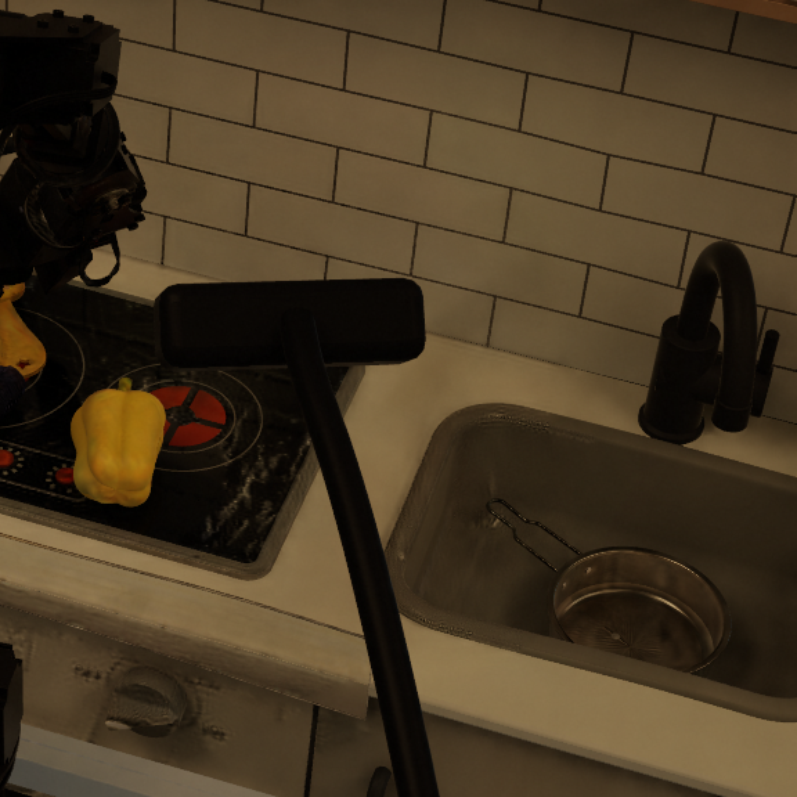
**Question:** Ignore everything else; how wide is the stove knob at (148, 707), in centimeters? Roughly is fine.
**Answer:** 4 centimetres

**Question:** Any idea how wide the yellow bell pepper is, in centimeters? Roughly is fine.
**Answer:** 5 centimetres

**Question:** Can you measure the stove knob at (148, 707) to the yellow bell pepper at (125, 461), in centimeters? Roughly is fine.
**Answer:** 13 centimetres

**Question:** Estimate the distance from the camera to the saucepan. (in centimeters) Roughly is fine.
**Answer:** 129 centimetres

